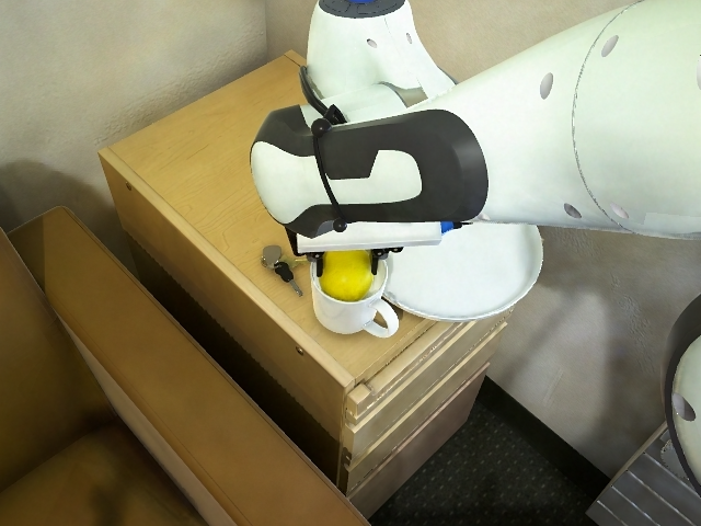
The camera is separated from the white mug at (330,315) by 83.5 centimeters.
Between pixel (414,196) and the keys at (283,270), the one closer to the camera is pixel (414,196).
Judging by eye, pixel (495,358) is 148.0 centimeters from the camera.
The camera's distance to pixel (616,442) comes out to 133.1 centimeters.
